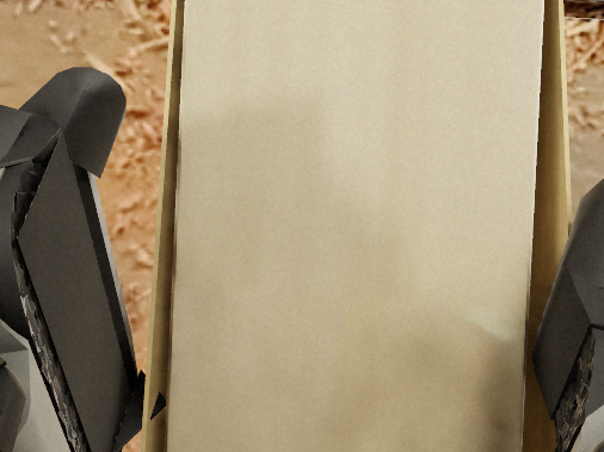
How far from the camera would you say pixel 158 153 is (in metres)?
0.350

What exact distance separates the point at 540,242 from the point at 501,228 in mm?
13

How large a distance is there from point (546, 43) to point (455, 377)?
51mm

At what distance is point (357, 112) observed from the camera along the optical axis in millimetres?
122

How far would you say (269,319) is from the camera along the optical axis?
0.407ft

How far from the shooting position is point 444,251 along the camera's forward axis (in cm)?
12.2

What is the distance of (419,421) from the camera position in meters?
0.123

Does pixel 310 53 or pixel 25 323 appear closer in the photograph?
pixel 25 323

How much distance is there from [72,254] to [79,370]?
0.016 metres

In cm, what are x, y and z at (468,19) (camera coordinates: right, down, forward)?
(2.3, -2.9, 12.0)

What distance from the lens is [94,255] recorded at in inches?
4.37

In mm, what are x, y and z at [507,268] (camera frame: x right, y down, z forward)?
(29, 6, 121)

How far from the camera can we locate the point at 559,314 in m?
0.113

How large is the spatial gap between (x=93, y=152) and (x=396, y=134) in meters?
0.043

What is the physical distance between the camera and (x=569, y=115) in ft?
1.281

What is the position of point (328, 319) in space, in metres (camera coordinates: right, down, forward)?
(0.004, 0.013, 0.123)

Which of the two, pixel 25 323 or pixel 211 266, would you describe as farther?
pixel 211 266

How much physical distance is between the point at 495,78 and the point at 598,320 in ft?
0.123

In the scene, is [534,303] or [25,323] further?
[534,303]

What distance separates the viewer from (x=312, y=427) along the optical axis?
0.124 meters
